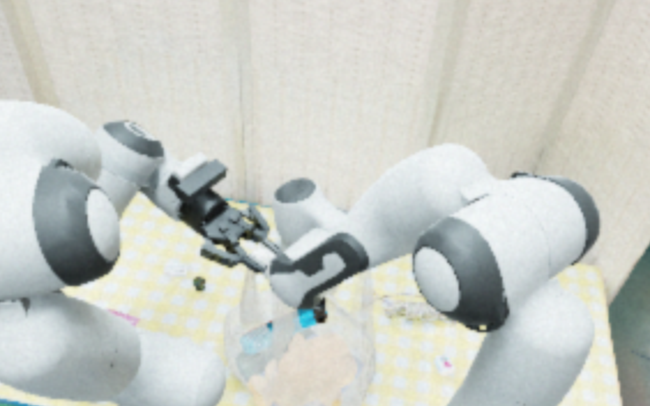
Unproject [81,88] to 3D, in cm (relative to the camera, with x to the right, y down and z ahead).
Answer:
(-60.4, -27.5, 153.3)

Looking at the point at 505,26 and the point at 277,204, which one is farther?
the point at 505,26

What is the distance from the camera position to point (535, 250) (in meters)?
0.528

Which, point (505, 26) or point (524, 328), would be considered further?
point (505, 26)

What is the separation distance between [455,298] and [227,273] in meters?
0.967

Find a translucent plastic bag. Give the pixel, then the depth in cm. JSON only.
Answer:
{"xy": [328, 363], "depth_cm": 106.4}

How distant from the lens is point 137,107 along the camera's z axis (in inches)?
60.80

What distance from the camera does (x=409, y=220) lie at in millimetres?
641

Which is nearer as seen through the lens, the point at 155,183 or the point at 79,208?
the point at 79,208

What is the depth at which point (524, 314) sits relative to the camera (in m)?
0.538

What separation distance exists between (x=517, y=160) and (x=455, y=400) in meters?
1.144

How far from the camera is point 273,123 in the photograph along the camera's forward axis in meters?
1.502

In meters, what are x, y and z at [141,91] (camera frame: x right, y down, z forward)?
(-0.452, -0.269, 1.513)

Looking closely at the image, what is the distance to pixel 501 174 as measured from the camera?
5.498 ft

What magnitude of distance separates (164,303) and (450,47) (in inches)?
33.58

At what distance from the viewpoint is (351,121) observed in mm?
1421

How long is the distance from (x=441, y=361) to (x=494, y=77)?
687mm

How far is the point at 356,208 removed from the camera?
72.7cm
